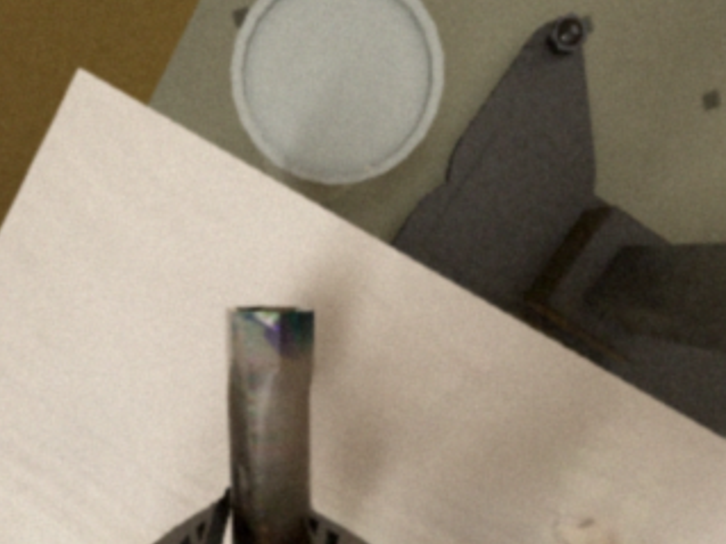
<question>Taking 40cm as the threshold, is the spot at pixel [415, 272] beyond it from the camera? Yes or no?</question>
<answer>no</answer>
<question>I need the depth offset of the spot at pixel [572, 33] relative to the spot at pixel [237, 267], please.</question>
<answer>69.6cm</answer>
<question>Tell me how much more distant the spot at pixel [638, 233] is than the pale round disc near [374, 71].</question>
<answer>34.9cm</answer>
